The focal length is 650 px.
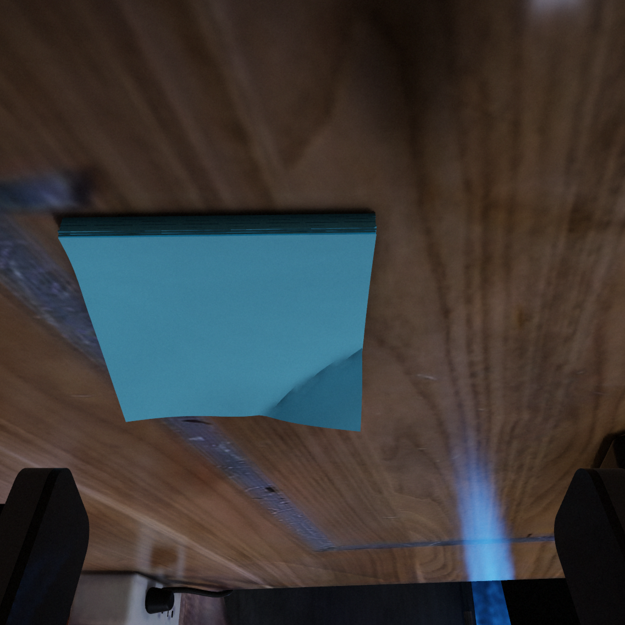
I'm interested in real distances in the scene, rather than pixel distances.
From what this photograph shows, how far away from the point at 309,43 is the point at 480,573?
2.083 feet

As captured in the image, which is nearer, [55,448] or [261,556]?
[55,448]

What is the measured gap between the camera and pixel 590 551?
0.341 feet

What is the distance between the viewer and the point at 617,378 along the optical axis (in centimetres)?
24.4

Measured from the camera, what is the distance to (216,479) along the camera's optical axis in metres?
0.353

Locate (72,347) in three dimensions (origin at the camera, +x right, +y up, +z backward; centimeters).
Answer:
(-8.1, -1.2, -21.7)

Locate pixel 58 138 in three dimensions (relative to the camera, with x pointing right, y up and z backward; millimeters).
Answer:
(-53, 36, -135)

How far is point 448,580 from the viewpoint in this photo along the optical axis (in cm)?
68.9

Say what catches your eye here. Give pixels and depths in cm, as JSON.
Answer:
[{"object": "white power outlet box", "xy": [130, 608], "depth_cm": 60.0}]

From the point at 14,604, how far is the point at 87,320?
0.407 ft

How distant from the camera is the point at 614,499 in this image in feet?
0.330

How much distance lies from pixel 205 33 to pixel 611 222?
108 mm

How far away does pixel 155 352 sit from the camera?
18.9 cm

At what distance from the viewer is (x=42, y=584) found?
0.317 ft

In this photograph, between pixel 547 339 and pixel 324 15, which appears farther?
pixel 547 339

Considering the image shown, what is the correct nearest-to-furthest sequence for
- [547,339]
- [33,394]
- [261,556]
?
[547,339] → [33,394] → [261,556]

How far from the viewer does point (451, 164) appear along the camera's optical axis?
14.4 cm

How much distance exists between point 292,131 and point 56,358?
135 millimetres
